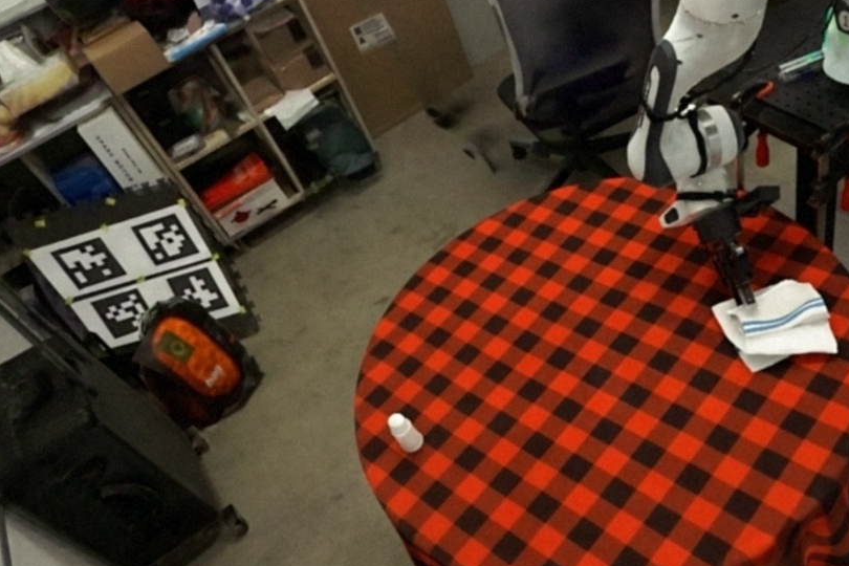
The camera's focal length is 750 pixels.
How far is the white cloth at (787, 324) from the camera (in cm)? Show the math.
True span ≈ 15.4 cm
Endpoints: (733, 344), (826, 310)
Span in the image = √((826 − 733)² + (344 − 310)²) = 99 px
Distance = focal length × true span ÷ span in the image = 750 × 15.4 ÷ 99 = 116.7 cm
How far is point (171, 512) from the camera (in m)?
2.00
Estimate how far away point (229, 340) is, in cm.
254.6
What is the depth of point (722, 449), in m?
1.15
